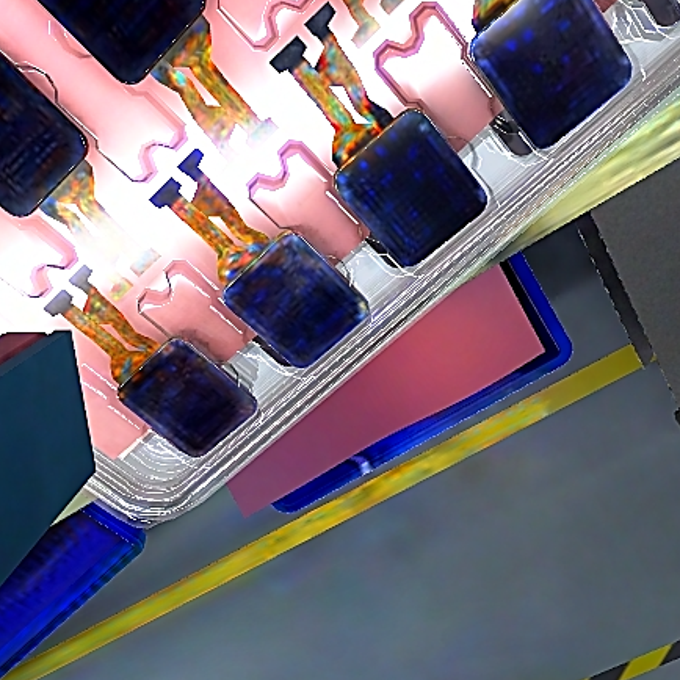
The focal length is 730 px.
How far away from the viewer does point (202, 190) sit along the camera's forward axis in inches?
8.71

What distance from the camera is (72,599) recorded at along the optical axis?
1.234 m

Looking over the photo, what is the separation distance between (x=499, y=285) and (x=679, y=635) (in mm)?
1099

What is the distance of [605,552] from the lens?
1.310 m

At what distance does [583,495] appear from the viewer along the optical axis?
125.5 cm

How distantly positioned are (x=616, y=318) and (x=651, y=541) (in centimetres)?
47.6

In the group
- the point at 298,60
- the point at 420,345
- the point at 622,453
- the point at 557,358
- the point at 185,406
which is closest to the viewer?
the point at 298,60

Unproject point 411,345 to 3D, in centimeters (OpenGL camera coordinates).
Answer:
(7.3, -0.6, -74.1)

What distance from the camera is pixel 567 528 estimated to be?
1287 mm

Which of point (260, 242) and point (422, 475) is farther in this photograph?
point (422, 475)

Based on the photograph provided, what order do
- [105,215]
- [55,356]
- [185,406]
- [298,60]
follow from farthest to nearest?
1. [185,406]
2. [105,215]
3. [298,60]
4. [55,356]

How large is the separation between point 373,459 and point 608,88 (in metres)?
0.702

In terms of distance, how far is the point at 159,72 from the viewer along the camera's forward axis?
0.688ft

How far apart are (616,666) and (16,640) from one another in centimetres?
118.3

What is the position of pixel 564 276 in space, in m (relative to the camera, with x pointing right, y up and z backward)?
(0.340, 0.096, -1.084)

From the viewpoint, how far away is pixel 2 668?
4.232ft

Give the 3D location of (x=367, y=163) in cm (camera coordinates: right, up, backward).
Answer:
(0.8, 5.1, -21.8)

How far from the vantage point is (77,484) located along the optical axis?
0.095 m

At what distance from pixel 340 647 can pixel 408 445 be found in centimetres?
74.9

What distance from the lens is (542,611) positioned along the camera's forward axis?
1.376 meters

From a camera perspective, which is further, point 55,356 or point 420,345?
point 420,345

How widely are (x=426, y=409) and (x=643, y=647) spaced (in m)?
1.008

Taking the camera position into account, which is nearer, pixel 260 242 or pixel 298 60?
pixel 298 60
